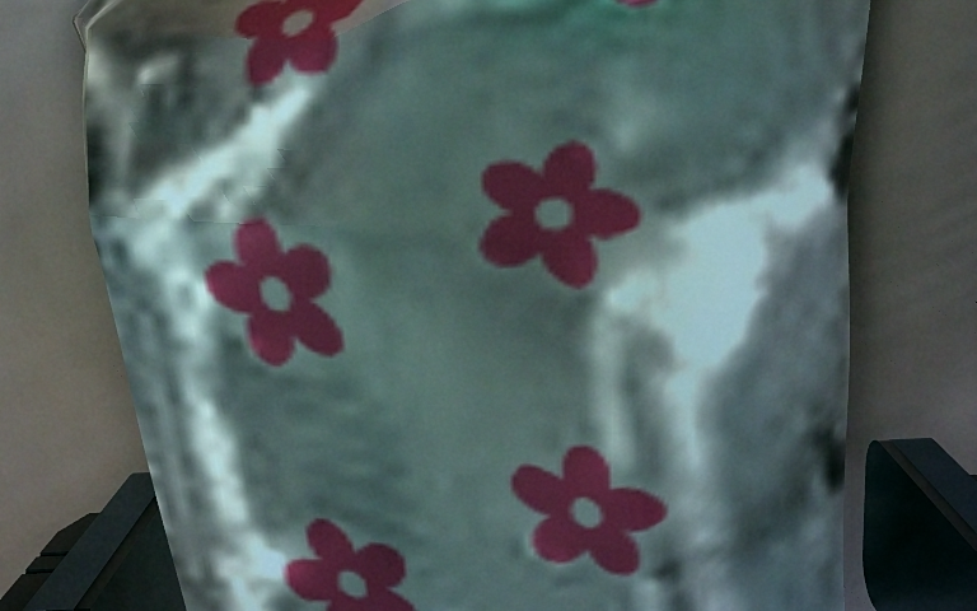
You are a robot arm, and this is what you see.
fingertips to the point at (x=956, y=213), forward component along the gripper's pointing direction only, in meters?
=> 0.007 meters.
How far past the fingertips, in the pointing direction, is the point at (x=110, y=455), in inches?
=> 0.5 inches.
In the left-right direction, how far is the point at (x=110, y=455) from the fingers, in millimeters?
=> Left by 60 millimeters.
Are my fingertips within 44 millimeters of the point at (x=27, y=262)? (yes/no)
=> No.
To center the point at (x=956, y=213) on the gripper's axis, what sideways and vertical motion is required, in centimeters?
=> Right by 5.5 centimeters, up by 3.8 centimeters.
